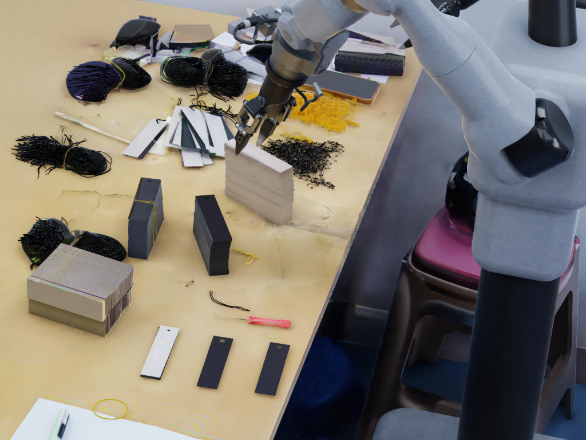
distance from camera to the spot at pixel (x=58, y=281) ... 2.88m
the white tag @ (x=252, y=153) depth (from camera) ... 3.16m
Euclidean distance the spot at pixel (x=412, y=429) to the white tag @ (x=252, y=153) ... 0.68m
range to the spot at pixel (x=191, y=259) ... 3.08m
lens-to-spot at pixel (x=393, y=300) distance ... 3.68m
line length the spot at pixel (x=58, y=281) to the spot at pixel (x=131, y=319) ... 0.13m
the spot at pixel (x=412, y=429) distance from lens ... 3.53m
